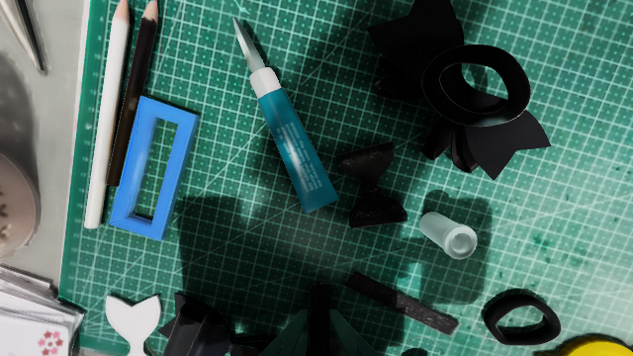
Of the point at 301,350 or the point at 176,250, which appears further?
the point at 176,250

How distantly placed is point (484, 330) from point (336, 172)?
0.146m

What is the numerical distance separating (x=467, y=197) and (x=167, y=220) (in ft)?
0.607

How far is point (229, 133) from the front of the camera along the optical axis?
12.8 centimetres

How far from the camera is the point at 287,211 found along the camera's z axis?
0.134 metres

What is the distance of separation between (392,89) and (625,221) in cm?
16.9

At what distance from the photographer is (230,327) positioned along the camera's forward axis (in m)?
0.145

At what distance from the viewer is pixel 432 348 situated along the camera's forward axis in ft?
0.477

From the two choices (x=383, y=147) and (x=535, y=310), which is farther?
(x=535, y=310)

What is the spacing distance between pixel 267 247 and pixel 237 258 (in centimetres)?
2.1

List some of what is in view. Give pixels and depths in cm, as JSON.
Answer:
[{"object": "blue rectangle template", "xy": [124, 205], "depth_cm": 12.9}, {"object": "white pencil", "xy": [115, 53], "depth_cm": 11.5}, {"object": "black pencil", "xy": [140, 69], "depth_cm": 11.7}, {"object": "teal glue tube", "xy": [311, 170], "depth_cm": 12.4}]

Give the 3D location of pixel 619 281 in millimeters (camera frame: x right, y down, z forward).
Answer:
(195, 66, 137)

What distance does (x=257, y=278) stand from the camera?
0.140 meters

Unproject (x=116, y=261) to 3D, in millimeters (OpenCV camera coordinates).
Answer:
(-131, 55, 140)

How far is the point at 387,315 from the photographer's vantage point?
14.3 centimetres

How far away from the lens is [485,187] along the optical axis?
13.0 cm

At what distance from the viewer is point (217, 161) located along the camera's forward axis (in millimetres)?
130
